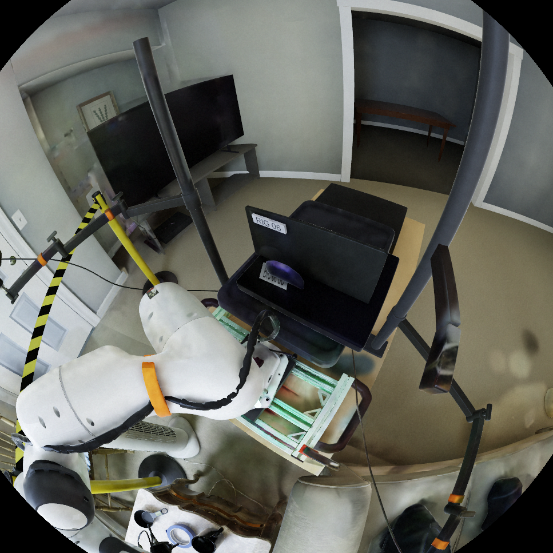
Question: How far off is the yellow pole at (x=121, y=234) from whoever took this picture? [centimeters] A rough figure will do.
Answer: 128

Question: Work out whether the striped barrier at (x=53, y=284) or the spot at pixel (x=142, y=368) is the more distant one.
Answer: striped barrier at (x=53, y=284)

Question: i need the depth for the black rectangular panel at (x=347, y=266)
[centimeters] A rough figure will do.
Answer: 46

